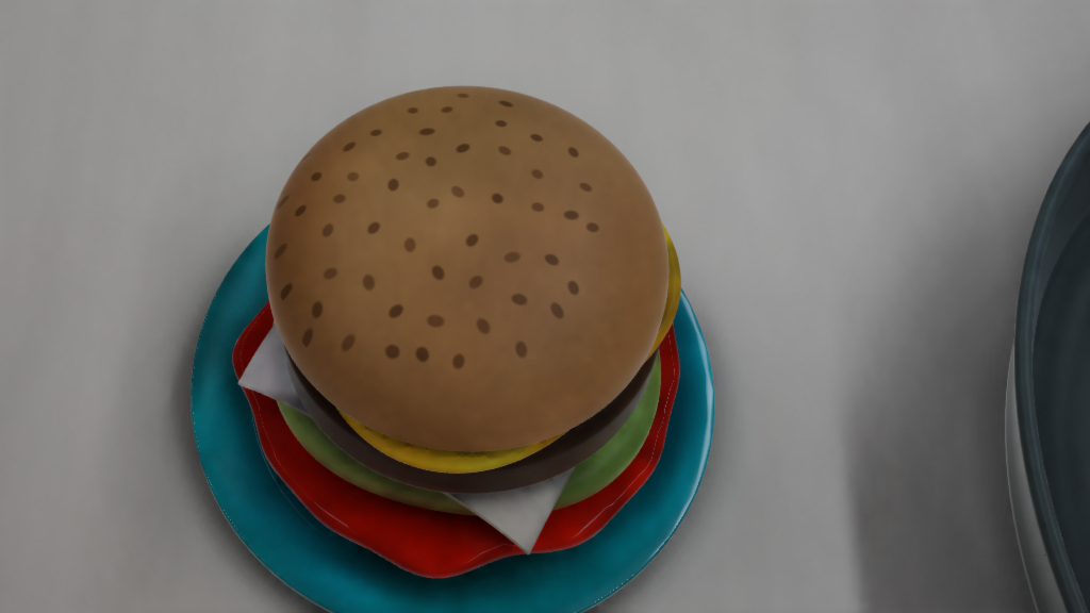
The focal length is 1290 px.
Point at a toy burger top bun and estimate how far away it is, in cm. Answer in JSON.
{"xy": [497, 226], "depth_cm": 19.3}
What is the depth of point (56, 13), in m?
0.29
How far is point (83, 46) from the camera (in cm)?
28.7
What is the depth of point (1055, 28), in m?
0.33
